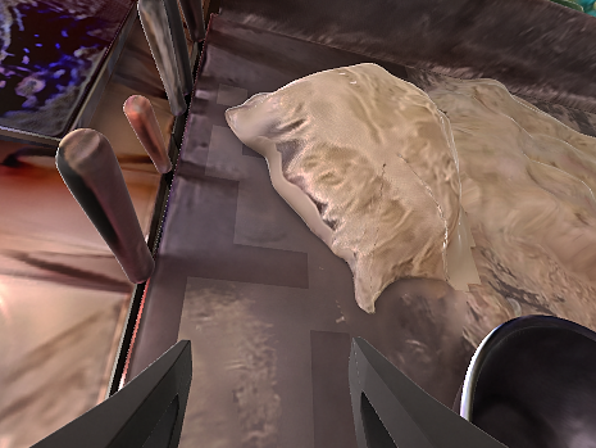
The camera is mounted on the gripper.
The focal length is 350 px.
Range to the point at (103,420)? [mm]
Depth: 63 mm.
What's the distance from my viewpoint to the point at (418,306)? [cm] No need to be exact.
It's 31 cm away.
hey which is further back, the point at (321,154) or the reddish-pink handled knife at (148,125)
Probably the point at (321,154).
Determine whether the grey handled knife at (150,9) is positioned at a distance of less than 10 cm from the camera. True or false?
false
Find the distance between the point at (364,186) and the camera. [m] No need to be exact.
It's about 0.30 m away.
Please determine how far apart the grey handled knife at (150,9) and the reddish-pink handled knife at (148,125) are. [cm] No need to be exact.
That's roughly 10 cm.
